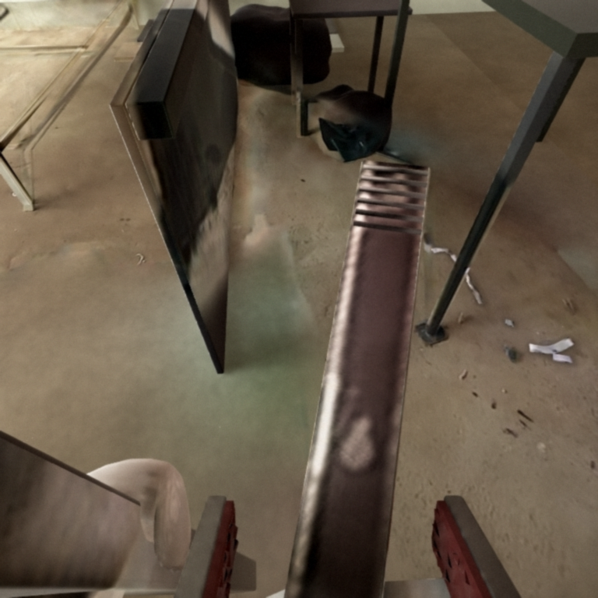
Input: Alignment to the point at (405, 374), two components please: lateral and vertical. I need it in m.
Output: 0.021 right, then 0.041 up
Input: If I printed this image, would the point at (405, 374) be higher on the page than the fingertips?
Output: yes
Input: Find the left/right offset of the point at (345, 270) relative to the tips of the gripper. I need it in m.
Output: 0.005 right
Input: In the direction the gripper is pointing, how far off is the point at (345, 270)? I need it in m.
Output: 0.033
